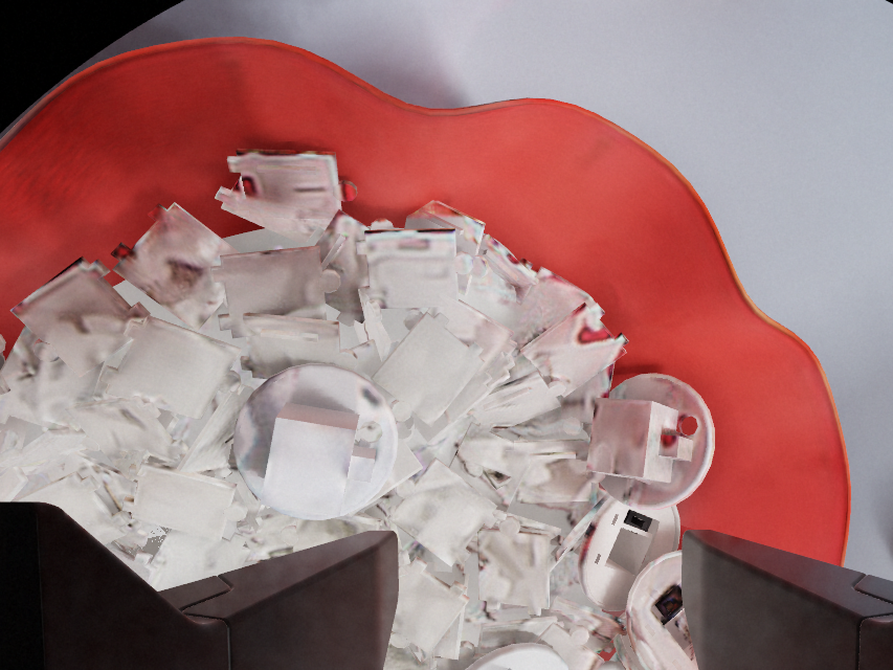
Query: What tool-frame translation puts the tip on the white housing at [662, 459]? I need it in centimeters.
Result: Right 2.8 centimetres / up 0.1 centimetres / forward 6.5 centimetres
Query: What tool-frame translation puts the tip on the flat rectangular plate at [268, 292]? I need it in centimeters.
Result: Left 5.3 centimetres / up 3.9 centimetres / forward 4.4 centimetres
Query: What tool-frame translation puts the tip on the clear round disc at [274, 451]? I need it in centimeters.
Result: Left 4.9 centimetres / up 1.0 centimetres / forward 3.3 centimetres
Query: What tool-frame translation puts the tip on the point at [663, 224]? I need it in centimeters.
Result: Right 2.6 centimetres / up 5.3 centimetres / forward 5.5 centimetres
Query: Give the lateral move that would center the gripper on the point at [401, 484]. I need it in centimeters.
Result: Left 3.0 centimetres
Query: Is the point at [555, 522] still farther away than 4 centimetres along the line the tool tip is pointing? Answer yes or no.
Result: Yes
